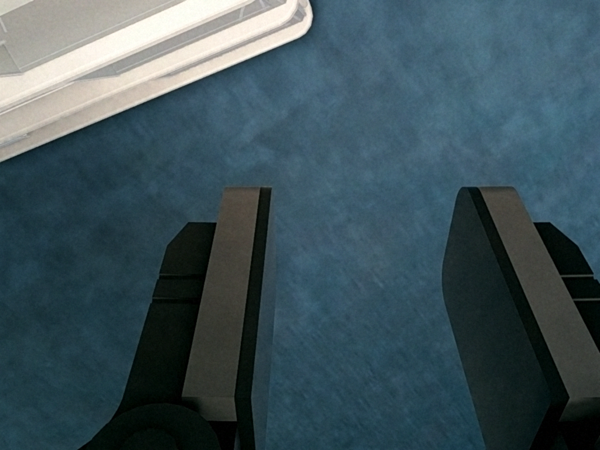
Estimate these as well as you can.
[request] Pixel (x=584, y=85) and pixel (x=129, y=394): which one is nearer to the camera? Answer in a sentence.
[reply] Between pixel (x=584, y=85) and pixel (x=129, y=394), the one closer to the camera is pixel (x=129, y=394).
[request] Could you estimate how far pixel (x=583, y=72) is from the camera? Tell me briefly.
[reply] The camera depth at pixel (x=583, y=72) is 25.9 cm.
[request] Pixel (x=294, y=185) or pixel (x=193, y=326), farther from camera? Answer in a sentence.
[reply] Of pixel (x=294, y=185) and pixel (x=193, y=326), the camera is farther from pixel (x=294, y=185).
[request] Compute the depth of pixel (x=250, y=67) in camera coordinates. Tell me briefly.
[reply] In camera coordinates, pixel (x=250, y=67) has a depth of 27.2 cm.
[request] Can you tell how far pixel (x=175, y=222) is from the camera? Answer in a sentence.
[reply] From where the picture was taken, pixel (x=175, y=222) is about 29.3 cm away.
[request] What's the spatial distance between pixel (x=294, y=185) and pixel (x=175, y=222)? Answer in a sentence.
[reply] A straight line from pixel (x=294, y=185) to pixel (x=175, y=222) would be 6.2 cm long.
